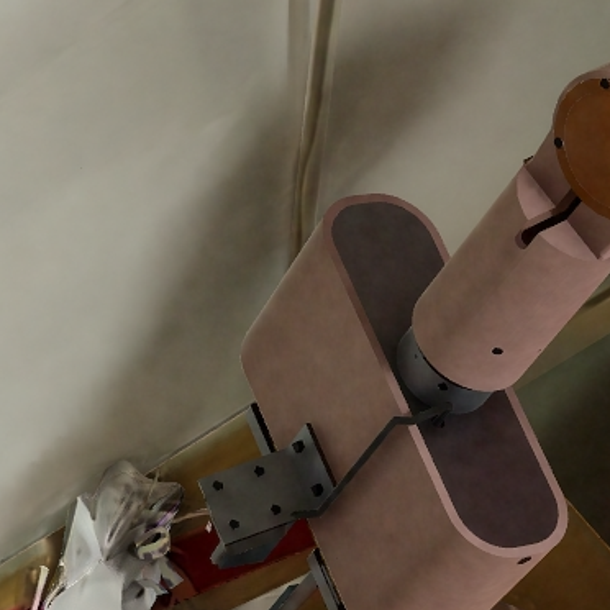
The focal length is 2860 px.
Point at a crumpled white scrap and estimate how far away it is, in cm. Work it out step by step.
Pixel: (138, 541)
Endpoints: (62, 548), (181, 580)
Size in pixels = sqrt((181 - 62)^2 + (580 - 548)^2) = 123 px
Actual size ≈ 5.0 cm
Depth = focal length * actual size / size in pixels = 2860 * 5.0 / 123 = 116.3 cm
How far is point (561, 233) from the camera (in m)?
0.903
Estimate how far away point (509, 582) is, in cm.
97.6
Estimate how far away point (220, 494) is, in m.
1.020
